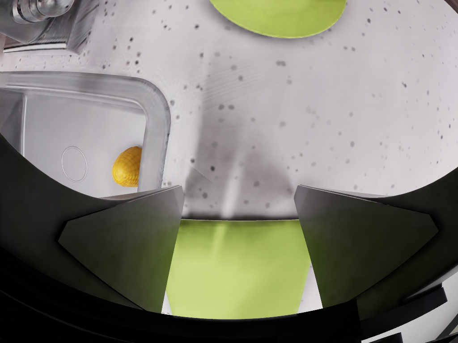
### fingertips to the spot at <344, 152>, forward component along the gripper's axis only? [cm] Digits only.
1.5

### what's the side-to-side gap from the fingers to the spot at <167, 100>
[cm] Digits only. Use signs: + is right.
-4.2

### If I'm looking through this camera, how far away is the spot at <167, 100>? [cm] Digits only.
11.7

### How far away along the pointing direction is the spot at <344, 124> from the gripper fingertips? [cm] Digits only.
2.4

